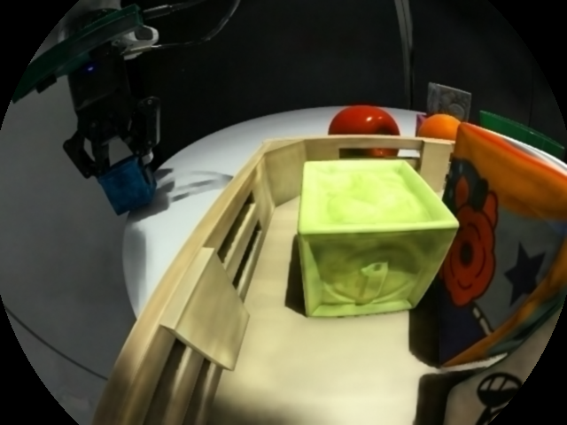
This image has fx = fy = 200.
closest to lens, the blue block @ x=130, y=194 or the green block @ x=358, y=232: The green block.
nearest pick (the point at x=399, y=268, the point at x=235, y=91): The point at x=399, y=268.
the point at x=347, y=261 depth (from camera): 65 mm.
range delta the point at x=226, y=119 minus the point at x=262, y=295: 870 mm.
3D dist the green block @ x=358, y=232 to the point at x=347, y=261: 16 mm.
